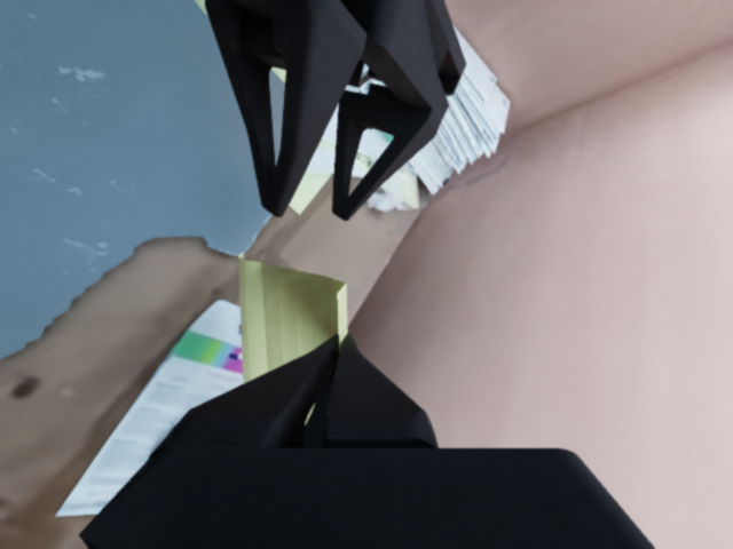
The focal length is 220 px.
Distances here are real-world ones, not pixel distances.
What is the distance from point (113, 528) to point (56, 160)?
34.6 cm

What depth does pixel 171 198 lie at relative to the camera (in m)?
0.259

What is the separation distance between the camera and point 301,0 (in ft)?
0.187

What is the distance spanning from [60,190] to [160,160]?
0.087 metres

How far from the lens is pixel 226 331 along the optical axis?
30.3cm

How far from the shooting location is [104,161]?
227mm

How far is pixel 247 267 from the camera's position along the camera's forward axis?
184 mm

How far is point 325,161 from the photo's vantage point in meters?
0.394

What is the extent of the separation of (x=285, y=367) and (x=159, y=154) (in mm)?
327

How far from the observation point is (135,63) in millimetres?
241

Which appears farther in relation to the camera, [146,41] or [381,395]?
[146,41]

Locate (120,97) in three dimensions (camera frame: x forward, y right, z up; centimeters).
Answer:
(23.4, -25.9, 18.7)

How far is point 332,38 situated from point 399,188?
439 mm

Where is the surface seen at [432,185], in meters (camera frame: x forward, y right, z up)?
(0.522, 0.155, 0.209)

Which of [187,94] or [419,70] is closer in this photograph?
[419,70]

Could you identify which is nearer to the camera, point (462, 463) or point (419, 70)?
point (462, 463)

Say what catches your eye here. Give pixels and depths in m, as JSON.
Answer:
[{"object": "flat blue sheet", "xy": [8, 351], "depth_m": 0.195}]

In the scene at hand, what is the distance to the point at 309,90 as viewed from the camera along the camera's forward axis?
0.071 metres
